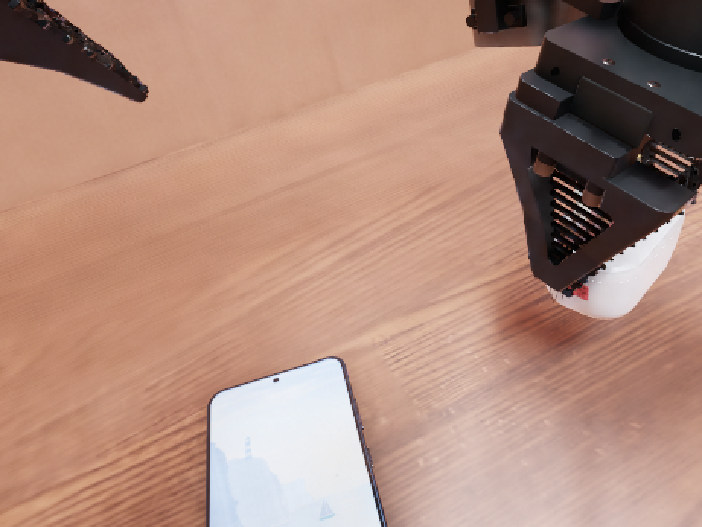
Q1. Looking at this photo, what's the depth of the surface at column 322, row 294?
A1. 386 mm

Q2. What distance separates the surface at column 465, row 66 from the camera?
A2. 674 mm

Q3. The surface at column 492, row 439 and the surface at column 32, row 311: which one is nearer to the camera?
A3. the surface at column 492, row 439

